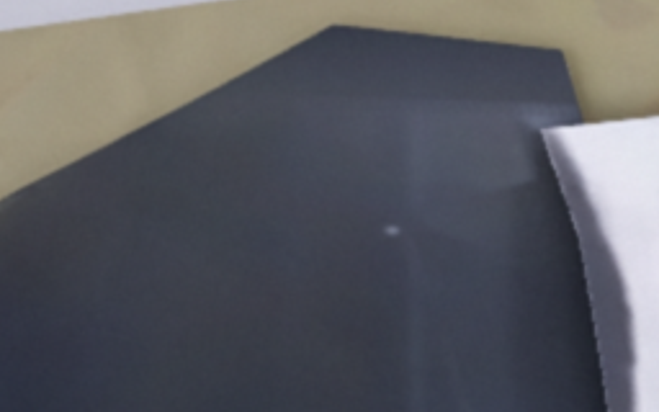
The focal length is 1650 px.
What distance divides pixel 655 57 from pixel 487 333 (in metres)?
0.109

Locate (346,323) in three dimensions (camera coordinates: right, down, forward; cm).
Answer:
(0.4, 3.0, 42.9)

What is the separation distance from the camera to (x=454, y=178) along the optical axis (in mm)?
455

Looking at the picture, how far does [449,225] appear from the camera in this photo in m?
0.446

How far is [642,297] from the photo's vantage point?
1.364ft

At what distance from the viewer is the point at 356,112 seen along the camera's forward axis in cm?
46.9

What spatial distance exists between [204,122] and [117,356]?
78 mm

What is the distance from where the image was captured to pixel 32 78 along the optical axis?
481 mm

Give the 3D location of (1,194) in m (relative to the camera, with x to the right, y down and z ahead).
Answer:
(-0.091, -0.003, 0.457)

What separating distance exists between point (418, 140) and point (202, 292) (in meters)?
0.076

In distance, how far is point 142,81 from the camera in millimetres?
480

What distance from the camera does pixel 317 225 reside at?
44.6 centimetres

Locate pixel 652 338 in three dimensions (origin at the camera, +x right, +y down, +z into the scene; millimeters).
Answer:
(79, 32, 410)

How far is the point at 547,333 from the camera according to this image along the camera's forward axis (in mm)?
428

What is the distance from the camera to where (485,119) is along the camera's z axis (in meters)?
0.466

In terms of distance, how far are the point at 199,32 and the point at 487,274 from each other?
0.391ft
